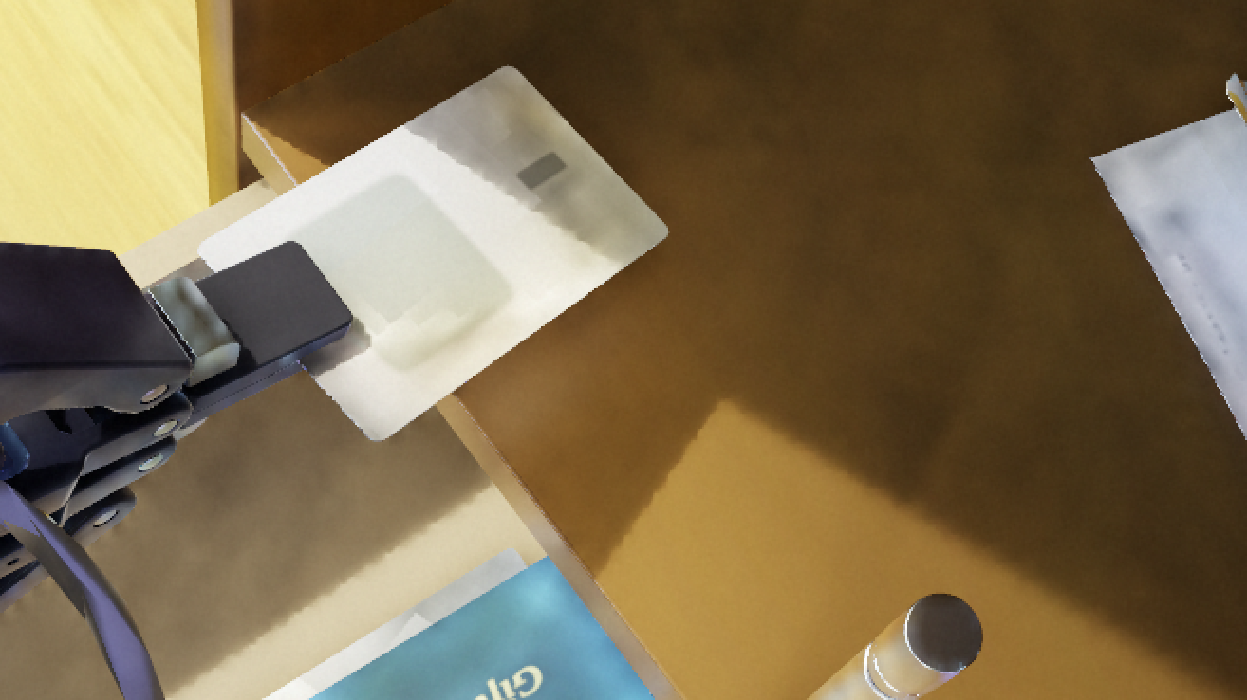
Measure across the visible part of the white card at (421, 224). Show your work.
Actual span: about 5.4 cm
Endpoints: (365, 146), (511, 348)
Span in the image = sqrt((511 - 365)^2 + (348 - 146)^2) = 249 px
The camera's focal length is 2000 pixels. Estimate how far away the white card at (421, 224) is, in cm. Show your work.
Distance from the camera = focal length * actual span / span in the image = 2000 * 5.4 / 249 = 43.4 cm
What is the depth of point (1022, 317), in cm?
49.5
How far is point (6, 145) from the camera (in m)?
1.593
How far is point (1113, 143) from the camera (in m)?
0.523
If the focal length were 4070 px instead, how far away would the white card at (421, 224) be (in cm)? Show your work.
Distance from the camera = focal length * actual span / span in the image = 4070 * 5.4 / 249 = 88.3 cm
